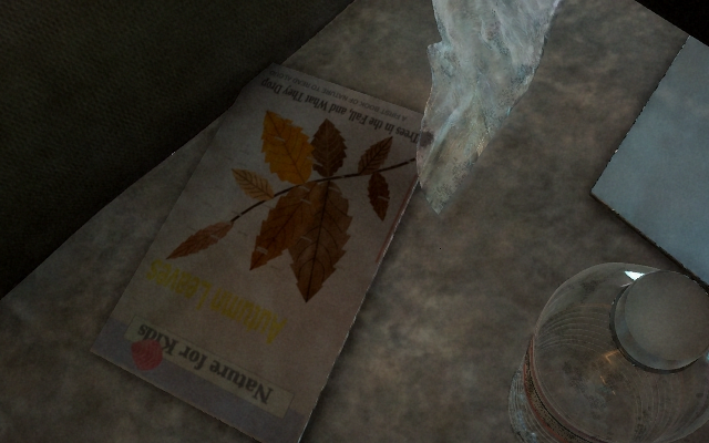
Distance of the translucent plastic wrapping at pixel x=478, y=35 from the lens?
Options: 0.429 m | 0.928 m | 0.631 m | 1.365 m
0.429 m
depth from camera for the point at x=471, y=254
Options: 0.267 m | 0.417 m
0.417 m
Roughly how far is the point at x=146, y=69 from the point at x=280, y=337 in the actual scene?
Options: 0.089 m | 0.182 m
0.182 m
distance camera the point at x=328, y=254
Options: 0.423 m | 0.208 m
0.423 m
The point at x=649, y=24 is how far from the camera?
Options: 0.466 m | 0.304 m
0.466 m
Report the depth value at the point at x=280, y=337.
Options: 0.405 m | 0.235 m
0.405 m
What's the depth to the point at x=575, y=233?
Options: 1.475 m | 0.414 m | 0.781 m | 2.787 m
0.414 m
